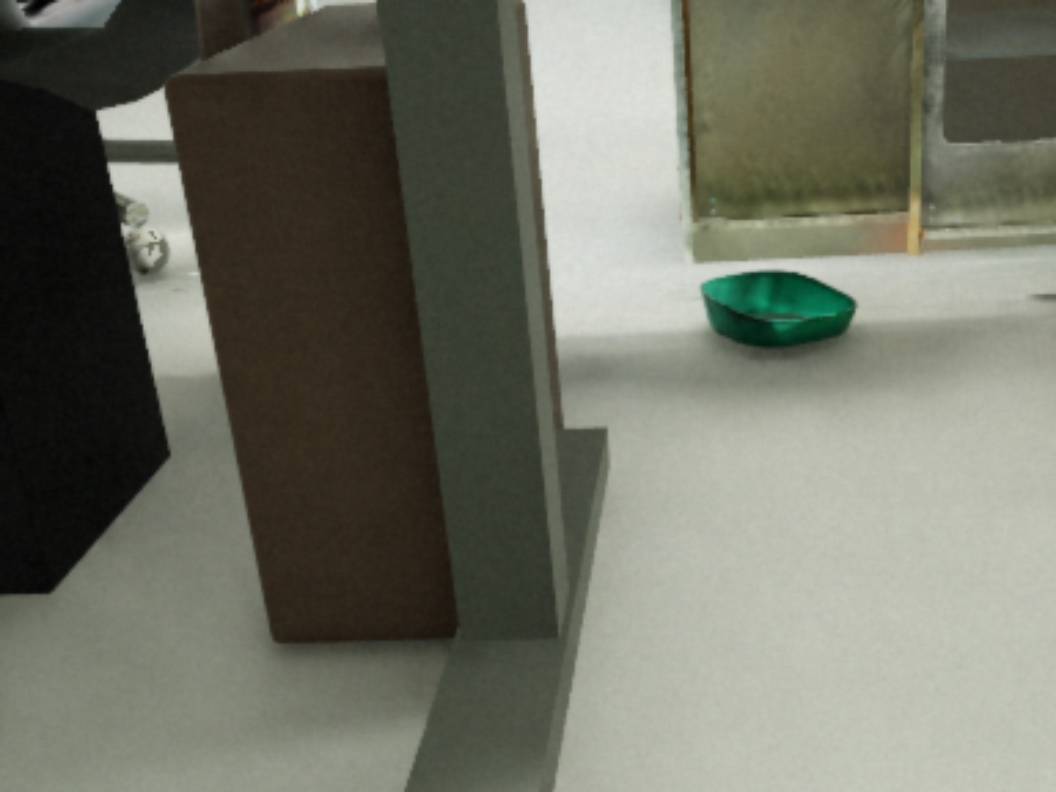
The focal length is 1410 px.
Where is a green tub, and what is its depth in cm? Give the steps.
Position in the image: (752, 298)
Opposite edges: (704, 309), (855, 309)
Size in the image = 855 - 704 = 151 px
True size ~ 15.3 cm
Distance = focal length * true size / size in the image = 1410 * 15.3 / 151 = 142.9 cm
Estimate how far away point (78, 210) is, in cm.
106.3
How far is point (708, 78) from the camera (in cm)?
160.4
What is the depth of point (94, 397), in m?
1.079
